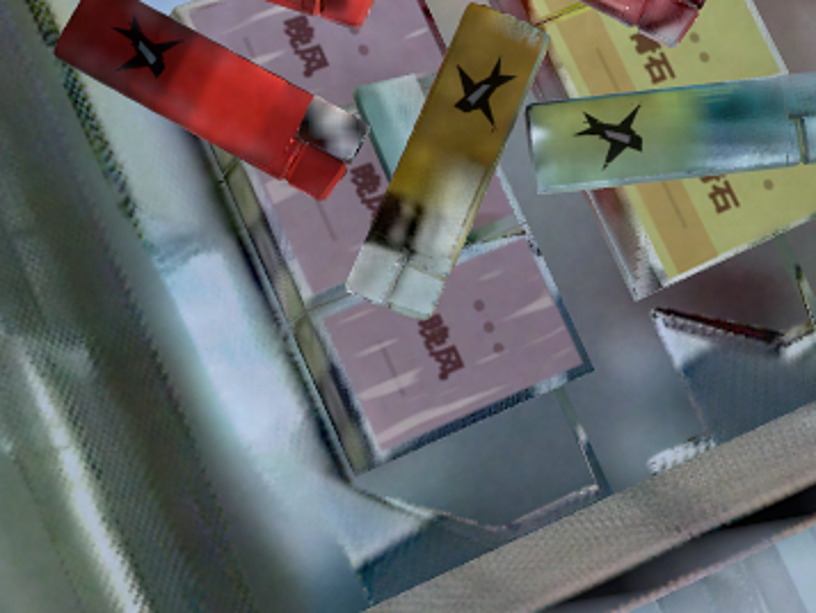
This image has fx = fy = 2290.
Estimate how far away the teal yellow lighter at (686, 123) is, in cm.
57.2
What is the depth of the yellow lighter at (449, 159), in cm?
57.8
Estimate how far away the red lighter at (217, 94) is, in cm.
58.3
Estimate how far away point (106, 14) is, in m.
0.582
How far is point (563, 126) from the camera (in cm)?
57.7
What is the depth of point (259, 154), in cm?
57.7
